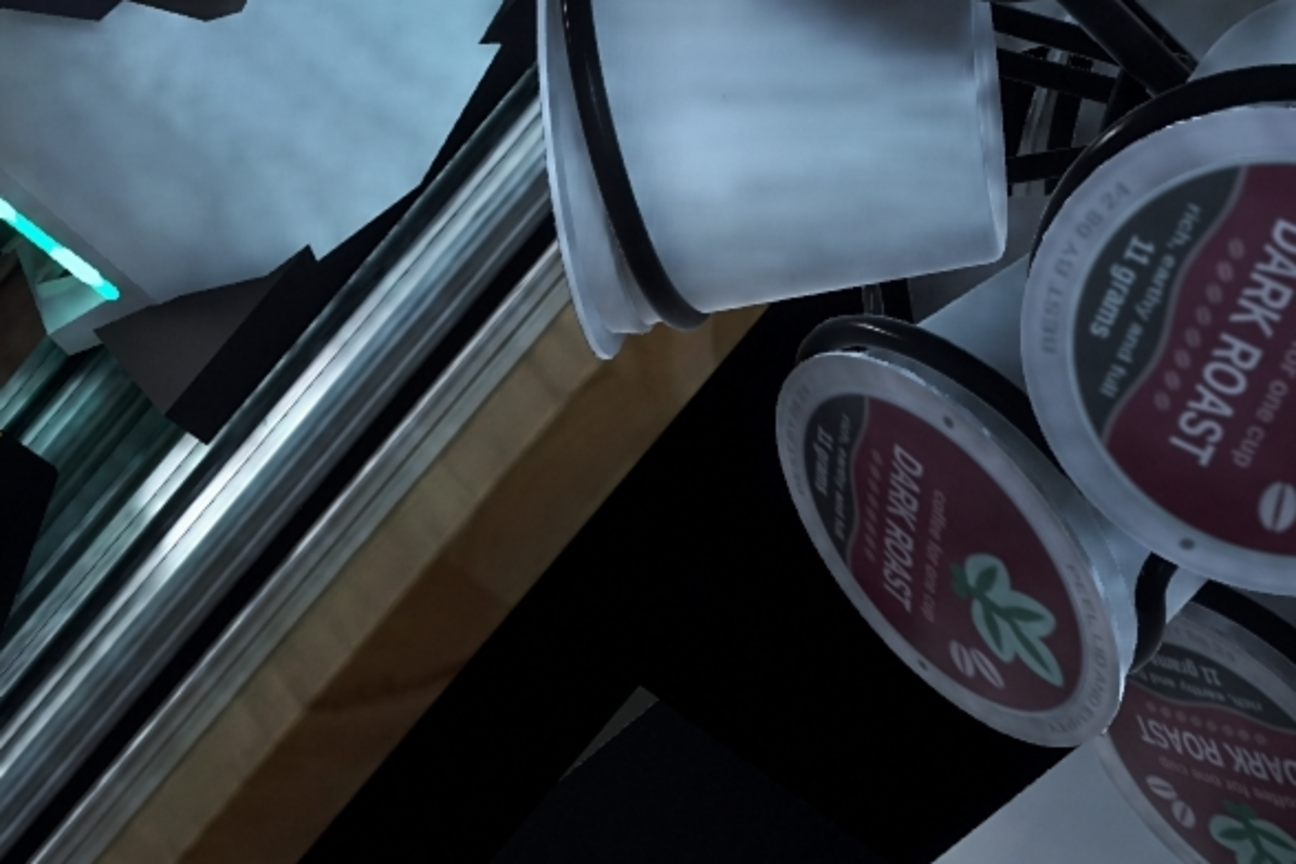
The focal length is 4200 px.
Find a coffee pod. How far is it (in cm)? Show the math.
Position in the image: (931, 574)
Opposite edges: (782, 385), (1122, 691)
Span in the image = sqrt((1122 - 782)^2 + (691 - 385)^2) = 457 px
Actual span ≈ 5.0 cm
Distance from the camera = focal length * actual span / span in the image = 4200 * 5.0 / 457 = 46.0 cm
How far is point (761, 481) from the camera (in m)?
1.098
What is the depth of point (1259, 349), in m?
0.384
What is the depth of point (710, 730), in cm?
113.7
